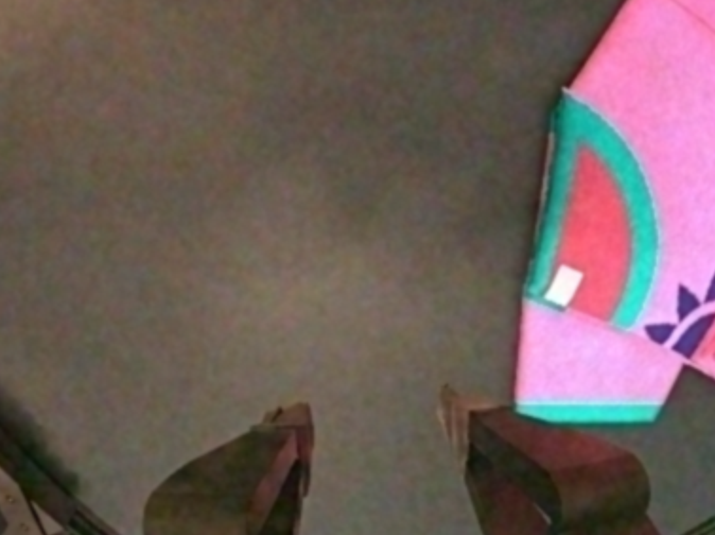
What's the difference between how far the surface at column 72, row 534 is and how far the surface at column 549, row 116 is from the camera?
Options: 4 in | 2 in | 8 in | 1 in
4 in

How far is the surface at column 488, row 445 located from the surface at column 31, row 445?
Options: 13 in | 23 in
13 in

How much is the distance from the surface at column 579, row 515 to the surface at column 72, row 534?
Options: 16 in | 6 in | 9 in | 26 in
16 in

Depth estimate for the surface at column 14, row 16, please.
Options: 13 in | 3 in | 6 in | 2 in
6 in

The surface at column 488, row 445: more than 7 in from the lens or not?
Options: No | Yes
No

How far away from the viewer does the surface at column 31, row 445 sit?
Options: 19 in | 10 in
10 in

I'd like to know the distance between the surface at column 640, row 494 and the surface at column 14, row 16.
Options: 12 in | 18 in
12 in

